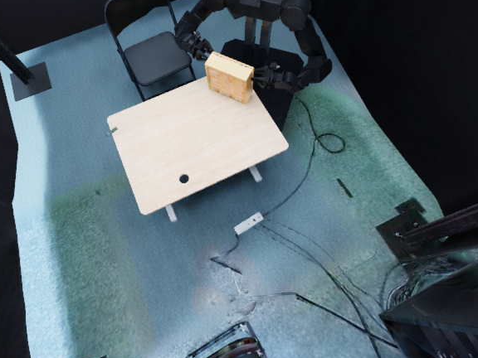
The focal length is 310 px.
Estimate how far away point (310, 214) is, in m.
2.03
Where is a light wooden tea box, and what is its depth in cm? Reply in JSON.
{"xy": [223, 78], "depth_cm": 159.0}
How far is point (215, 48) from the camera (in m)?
2.68
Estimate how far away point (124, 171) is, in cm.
222.9
